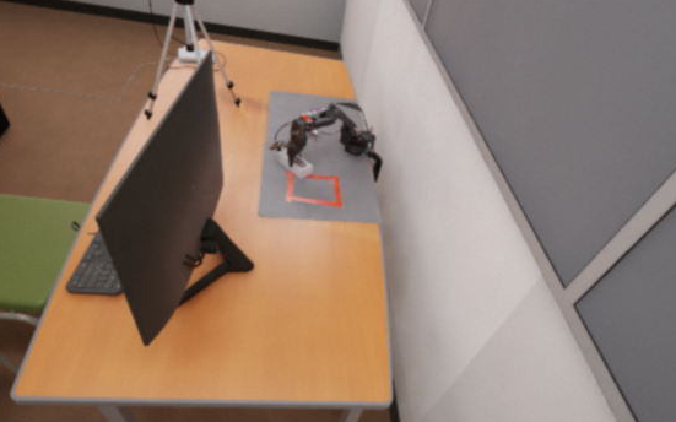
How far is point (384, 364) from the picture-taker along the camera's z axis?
3.220 ft

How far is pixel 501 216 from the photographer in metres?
0.877

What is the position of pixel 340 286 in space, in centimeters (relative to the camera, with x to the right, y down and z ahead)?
(1.2, 21.2, 113.0)

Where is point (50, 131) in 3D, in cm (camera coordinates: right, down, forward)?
(-168.2, -47.2, 253.7)

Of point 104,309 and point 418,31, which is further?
point 418,31

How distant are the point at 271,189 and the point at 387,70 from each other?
3.364 feet

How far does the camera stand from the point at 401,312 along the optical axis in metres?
1.559

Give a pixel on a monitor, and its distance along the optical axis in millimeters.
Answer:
(162, 205), 758 millimeters

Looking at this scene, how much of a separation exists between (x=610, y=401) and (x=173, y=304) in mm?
820

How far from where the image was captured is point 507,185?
843 millimetres

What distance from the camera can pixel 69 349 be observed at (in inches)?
36.53

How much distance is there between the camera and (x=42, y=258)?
141.0 centimetres

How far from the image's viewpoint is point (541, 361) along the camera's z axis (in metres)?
0.712

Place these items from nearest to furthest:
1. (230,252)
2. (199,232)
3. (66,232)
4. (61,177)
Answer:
(199,232), (230,252), (66,232), (61,177)

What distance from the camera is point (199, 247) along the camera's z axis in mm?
1006

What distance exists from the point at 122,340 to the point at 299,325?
0.397 m

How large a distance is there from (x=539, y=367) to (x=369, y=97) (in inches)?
76.79

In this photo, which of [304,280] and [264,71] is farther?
[264,71]
